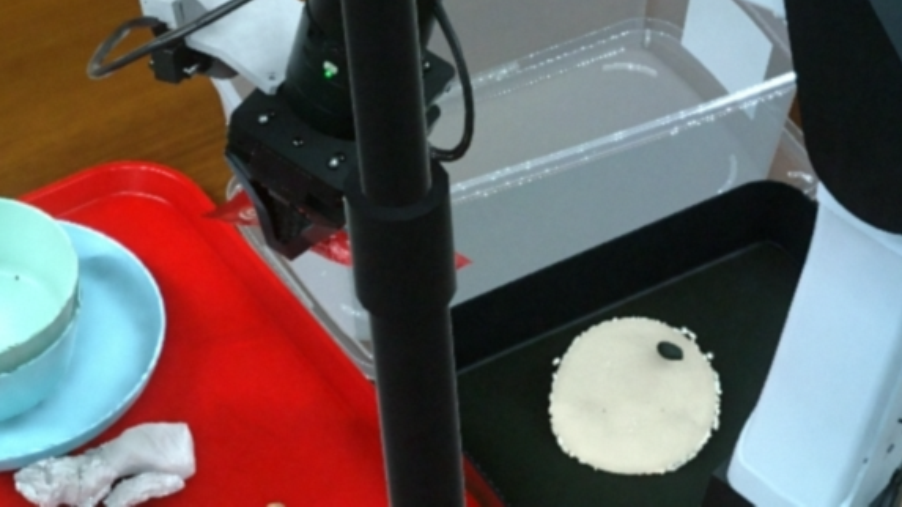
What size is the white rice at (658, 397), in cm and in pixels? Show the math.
Real span ~ 8.8 cm
Edges: (552, 387), (719, 404)
Span in the image = sqrt((719 - 552)**2 + (404 - 387)**2) = 168 px
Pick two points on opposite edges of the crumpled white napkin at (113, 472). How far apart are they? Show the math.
Real span ~ 8.7 cm
Edges: (31, 500), (193, 446)
Span in the image = sqrt((193 - 31)**2 + (500 - 446)**2) = 171 px
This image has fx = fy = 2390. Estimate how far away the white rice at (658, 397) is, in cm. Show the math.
Depth = focal length * real span / span in the image = 2390 * 8.8 / 168 = 125.2 cm
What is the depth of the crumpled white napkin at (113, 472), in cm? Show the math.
Depth = focal length * real span / span in the image = 2390 * 8.7 / 171 = 121.6 cm
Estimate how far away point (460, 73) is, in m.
1.023
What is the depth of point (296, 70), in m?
1.066
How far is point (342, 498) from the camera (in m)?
1.233
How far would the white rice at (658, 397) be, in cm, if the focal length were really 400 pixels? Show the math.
Depth = focal length * real span / span in the image = 400 * 8.8 / 168 = 21.0 cm
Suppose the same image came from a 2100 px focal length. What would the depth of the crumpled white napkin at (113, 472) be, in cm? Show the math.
Depth = focal length * real span / span in the image = 2100 * 8.7 / 171 = 106.8 cm
